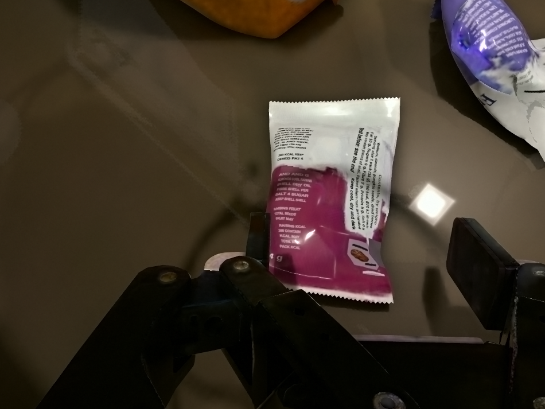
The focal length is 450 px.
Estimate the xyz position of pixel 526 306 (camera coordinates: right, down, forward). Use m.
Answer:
(0.055, 0.022, 0.097)

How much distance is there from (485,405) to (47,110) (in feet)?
1.10

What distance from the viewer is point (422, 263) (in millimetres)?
241

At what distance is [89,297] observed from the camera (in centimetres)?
29.3

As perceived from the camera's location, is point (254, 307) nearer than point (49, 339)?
Yes

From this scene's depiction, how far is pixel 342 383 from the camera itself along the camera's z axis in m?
0.07

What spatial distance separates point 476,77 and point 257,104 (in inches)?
5.01

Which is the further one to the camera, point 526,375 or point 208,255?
point 208,255

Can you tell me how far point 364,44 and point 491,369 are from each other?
0.22m

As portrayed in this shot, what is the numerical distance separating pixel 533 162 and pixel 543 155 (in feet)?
0.04

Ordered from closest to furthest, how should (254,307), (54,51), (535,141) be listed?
(254,307) → (535,141) → (54,51)

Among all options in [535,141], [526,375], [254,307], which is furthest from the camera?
[535,141]

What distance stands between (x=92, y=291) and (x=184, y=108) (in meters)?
0.13

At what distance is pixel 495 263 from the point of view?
0.13 meters

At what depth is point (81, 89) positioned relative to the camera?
12.65 inches

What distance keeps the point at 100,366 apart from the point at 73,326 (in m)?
0.24

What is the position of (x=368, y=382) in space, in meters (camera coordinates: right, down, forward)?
(0.016, 0.030, 0.075)

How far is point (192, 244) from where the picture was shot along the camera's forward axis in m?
0.28

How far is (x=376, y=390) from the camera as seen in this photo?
7.3 centimetres

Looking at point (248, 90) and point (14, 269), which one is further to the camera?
point (14, 269)

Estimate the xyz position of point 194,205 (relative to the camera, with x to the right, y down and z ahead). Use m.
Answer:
(-0.049, 0.001, 0.283)

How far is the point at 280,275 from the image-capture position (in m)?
0.22

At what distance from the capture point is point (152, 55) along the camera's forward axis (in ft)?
1.01
